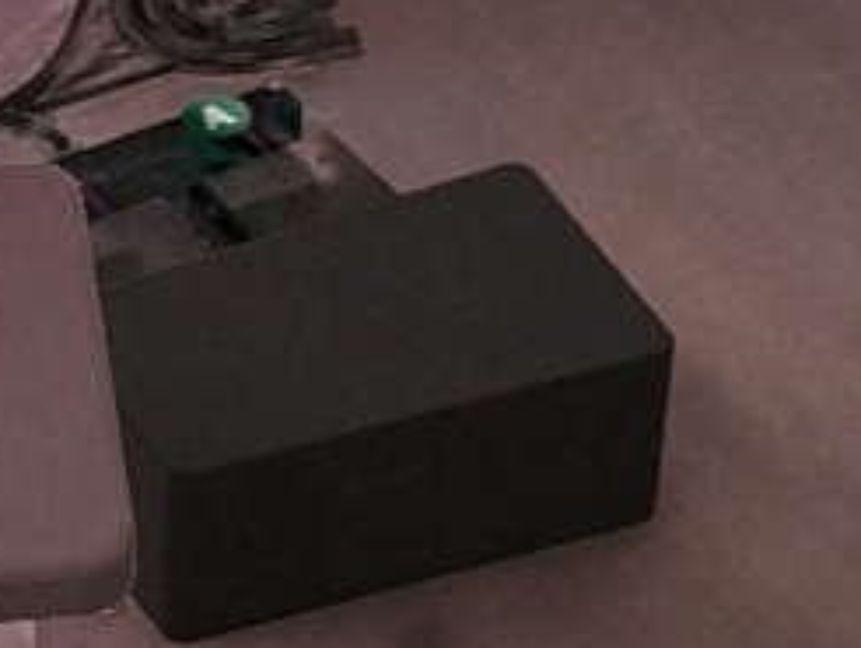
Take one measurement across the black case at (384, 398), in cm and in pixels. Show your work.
Physical size ≈ 21.7 cm
Edges: (336, 214), (431, 577)
Apparent size = √((431 − 336)² + (577 − 214)²) = 375 px
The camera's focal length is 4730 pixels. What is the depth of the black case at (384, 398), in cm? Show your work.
Distance = focal length × physical size ÷ apparent size = 4730 × 21.7 ÷ 375 = 273.7 cm
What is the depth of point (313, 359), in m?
2.617
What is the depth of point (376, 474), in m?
2.600
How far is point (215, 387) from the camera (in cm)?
260.2
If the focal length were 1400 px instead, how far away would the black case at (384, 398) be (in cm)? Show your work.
Distance = focal length × physical size ÷ apparent size = 1400 × 21.7 ÷ 375 = 81.0 cm
